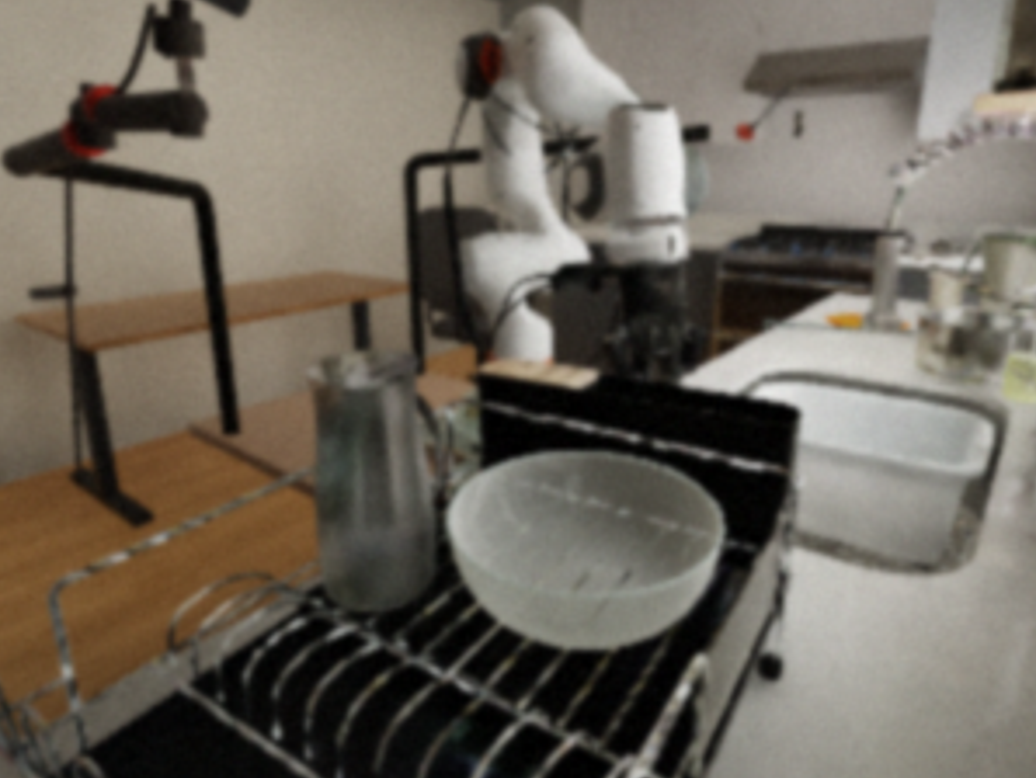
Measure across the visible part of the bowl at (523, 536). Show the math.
Real size ≈ 18.2 cm
Edges: (451, 550), (719, 550)
Apparent size = 719 - 451 = 268 px
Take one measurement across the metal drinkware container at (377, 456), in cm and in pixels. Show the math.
Real size ≈ 17.7 cm
Edges: (371, 350), (387, 607)
Apparent size = √((387 - 371)² + (607 - 350)²) = 257 px
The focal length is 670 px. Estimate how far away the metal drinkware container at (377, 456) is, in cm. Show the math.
Depth = focal length × real size / apparent size = 670 × 17.7 / 257 = 46.1 cm
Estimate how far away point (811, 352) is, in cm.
142.8
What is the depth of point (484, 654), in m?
0.460
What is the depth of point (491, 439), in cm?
66.9
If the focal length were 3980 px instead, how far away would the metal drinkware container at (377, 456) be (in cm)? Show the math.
Depth = focal length × real size / apparent size = 3980 × 17.7 / 257 = 274.1 cm
